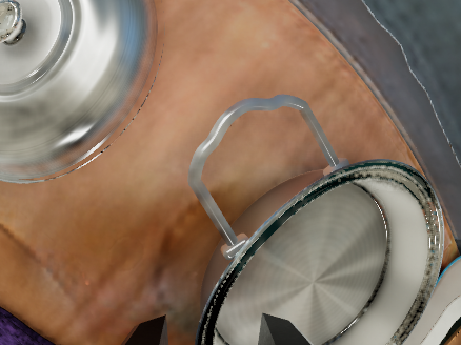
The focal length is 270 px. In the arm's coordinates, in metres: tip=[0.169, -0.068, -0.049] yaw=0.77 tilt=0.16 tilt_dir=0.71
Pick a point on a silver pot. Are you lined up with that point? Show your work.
Silver pot: at (322, 255)
Spot straight below the gripper: (211, 335)
Gap right in the image ~ 0.047 m
Gap up in the image ~ 0.018 m
Image right, in the arm's axes = (cos(yaw), sin(yaw)) = (cos(0.77), sin(0.77)) = (0.718, 0.696)
Image up, in the arm's axes = (-sin(yaw), cos(yaw)) = (-0.696, 0.718)
Move = gap right * image right + gap up * image up = 0.047 * (0.718, 0.696) + 0.018 * (-0.696, 0.718) = (0.021, 0.046) m
Target = tip + move = (0.169, -0.068) + (0.021, 0.046) = (0.190, -0.022) m
Length of the move = sqrt(0.021**2 + 0.046**2) = 0.051 m
Lined up (within 0.02 m)? 0.051 >= 0.02, so no
